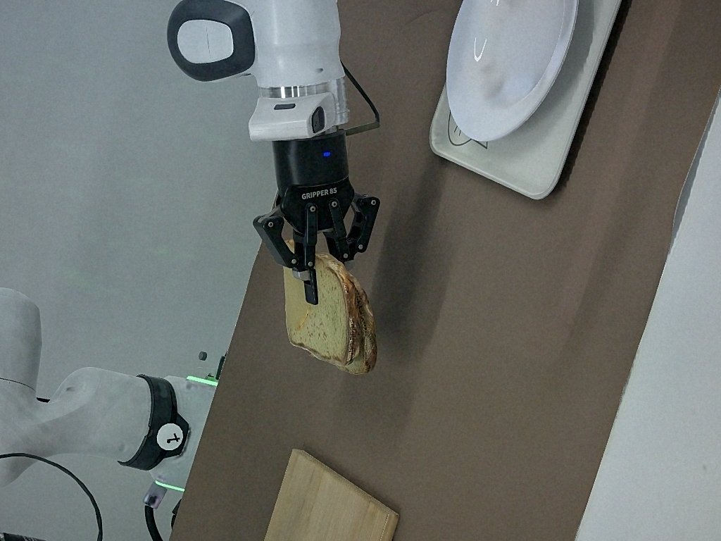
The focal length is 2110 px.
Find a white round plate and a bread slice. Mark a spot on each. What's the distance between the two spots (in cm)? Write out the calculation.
White round plate: at (509, 49), depth ≈ 214.8 cm
Bread slice: at (336, 336), depth ≈ 212.8 cm
Difference across the image ≈ 34.1 cm
Depth difference = 214.8 − 212.8 = 2.0 cm
Distance = √(difference across the image² + depth difference²) = √(34.1² + 2.0²) = 34.2 cm
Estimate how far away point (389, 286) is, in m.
2.272
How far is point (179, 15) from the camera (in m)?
2.109
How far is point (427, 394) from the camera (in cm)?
215.3
